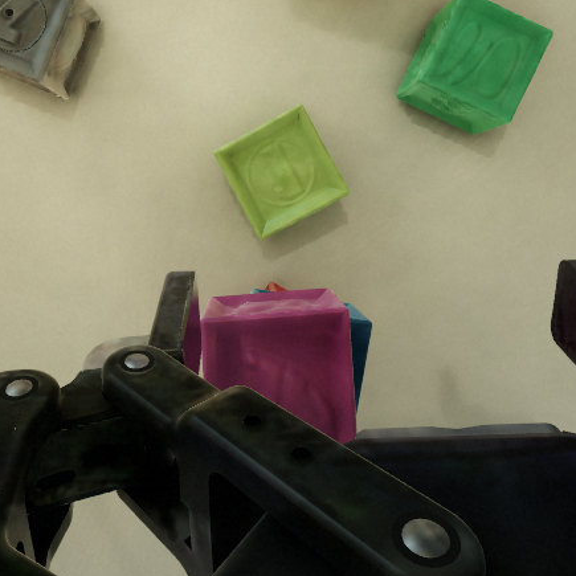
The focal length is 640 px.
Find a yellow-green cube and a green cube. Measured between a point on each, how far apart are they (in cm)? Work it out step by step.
Yellow-green cube: at (291, 156), depth ≈ 34.3 cm
Green cube: at (481, 89), depth ≈ 34.2 cm
Difference across the image ≈ 10.7 cm
Depth difference = 34.3 - 34.2 = 0.1 cm
Straight-line distance = sqrt(difference across the image^2 + depth difference^2) = sqrt(10.7^2 + 0.1^2) = 10.7 cm
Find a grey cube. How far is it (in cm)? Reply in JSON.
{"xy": [5, 31], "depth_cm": 34.2}
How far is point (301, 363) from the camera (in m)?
0.234
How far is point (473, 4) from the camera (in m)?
0.342
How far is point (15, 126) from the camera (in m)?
0.394
